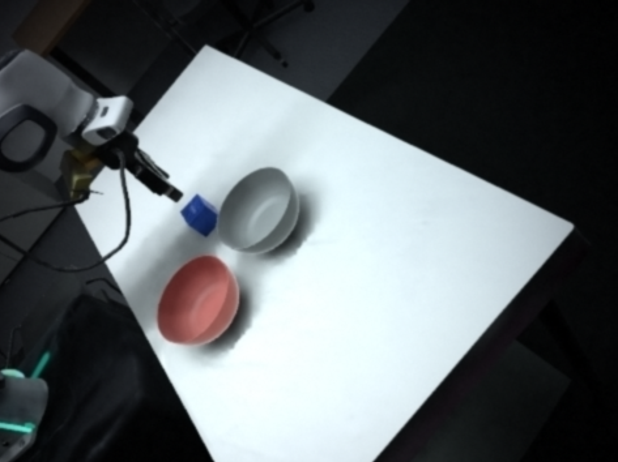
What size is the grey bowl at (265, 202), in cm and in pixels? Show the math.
Physical span ≈ 17.4 cm
Edges: (226, 245), (291, 180)
Span in pixels = √((291 - 226)² + (245 - 180)²) = 92 px
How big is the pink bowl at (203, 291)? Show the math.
Physical span ≈ 17.4 cm
Edges: (164, 337), (231, 271)
Span in pixels = √((231 - 164)² + (337 - 271)²) = 94 px
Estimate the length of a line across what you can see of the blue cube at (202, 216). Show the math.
Physical span ≈ 7.6 cm
Edges: (188, 203), (214, 228)
Span in pixels = √((214 - 188)² + (228 - 203)²) = 36 px
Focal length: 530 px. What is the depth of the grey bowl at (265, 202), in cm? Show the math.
Depth = focal length · physical span / span in pixels = 530 · 17.4 / 92 = 100.2 cm
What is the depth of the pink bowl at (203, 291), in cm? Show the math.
Depth = focal length · physical span / span in pixels = 530 · 17.4 / 94 = 98.1 cm
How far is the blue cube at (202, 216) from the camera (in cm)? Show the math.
Depth = focal length · physical span / span in pixels = 530 · 7.6 / 36 = 111.9 cm
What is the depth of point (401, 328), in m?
0.766
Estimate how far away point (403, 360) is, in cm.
74.2
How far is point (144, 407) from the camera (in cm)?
94.5
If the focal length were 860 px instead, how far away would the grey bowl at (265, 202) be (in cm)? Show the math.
Depth = focal length · physical span / span in pixels = 860 · 17.4 / 92 = 162.7 cm
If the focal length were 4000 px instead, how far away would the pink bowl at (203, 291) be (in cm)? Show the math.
Depth = focal length · physical span / span in pixels = 4000 · 17.4 / 94 = 740.4 cm
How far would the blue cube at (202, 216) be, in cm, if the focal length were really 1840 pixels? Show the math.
Depth = focal length · physical span / span in pixels = 1840 · 7.6 / 36 = 388.4 cm
